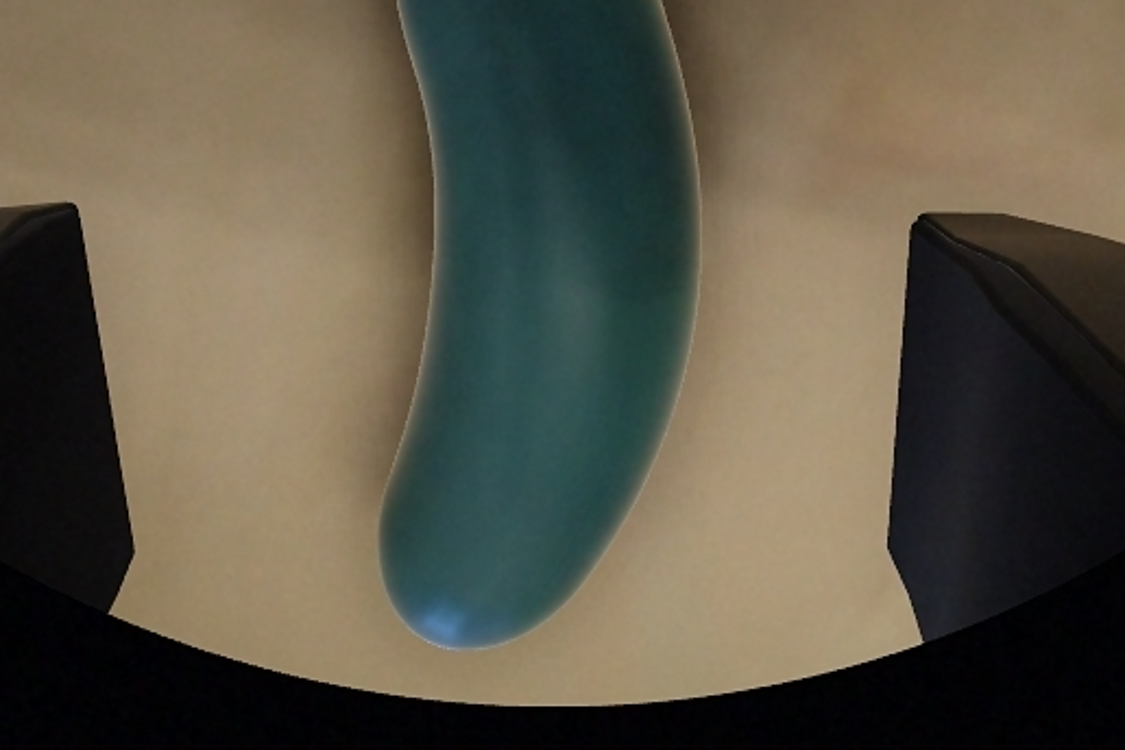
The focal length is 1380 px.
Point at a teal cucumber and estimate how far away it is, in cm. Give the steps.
Location: (515, 378)
Opposite edges: (434, 235), (701, 242)
Apparent size = √((701 - 434)² + (242 - 235)²) = 267 px
Real size ≈ 2.1 cm
Depth = focal length × real size / apparent size = 1380 × 2.1 / 267 = 10.9 cm
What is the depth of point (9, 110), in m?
0.127
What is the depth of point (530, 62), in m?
0.100
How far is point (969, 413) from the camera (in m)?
0.069
